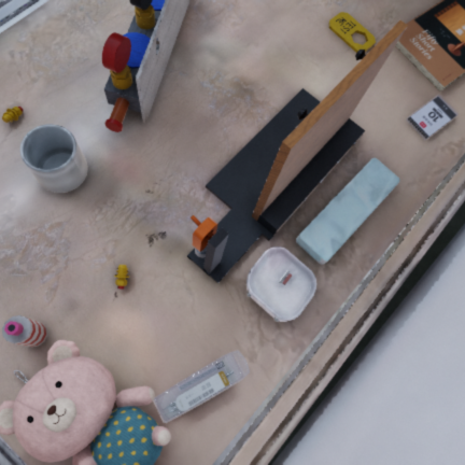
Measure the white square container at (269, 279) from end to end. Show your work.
True size: about 9.1 cm
Opposite edges: (256, 262), (305, 307)
Apparent size = sqrt((305 - 256)^2 + (307 - 262)^2) = 67 px
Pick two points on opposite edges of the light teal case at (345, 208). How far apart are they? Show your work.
True size: about 5.7 cm
Opposite edges: (333, 197), (361, 222)
Apparent size = sqrt((361 - 333)^2 + (222 - 197)^2) = 38 px
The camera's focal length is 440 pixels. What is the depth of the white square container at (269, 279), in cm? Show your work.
Depth = focal length * true size / apparent size = 440 * 9.1 / 67 = 59.8 cm
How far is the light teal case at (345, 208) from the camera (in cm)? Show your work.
Depth = focal length * true size / apparent size = 440 * 5.7 / 38 = 66.0 cm
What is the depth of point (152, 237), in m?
0.65
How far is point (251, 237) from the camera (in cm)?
65.8
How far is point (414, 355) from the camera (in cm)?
52.5
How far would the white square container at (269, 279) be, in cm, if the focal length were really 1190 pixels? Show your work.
Depth = focal length * true size / apparent size = 1190 * 9.1 / 67 = 161.6 cm
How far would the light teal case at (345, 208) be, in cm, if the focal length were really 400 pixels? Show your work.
Depth = focal length * true size / apparent size = 400 * 5.7 / 38 = 60.0 cm
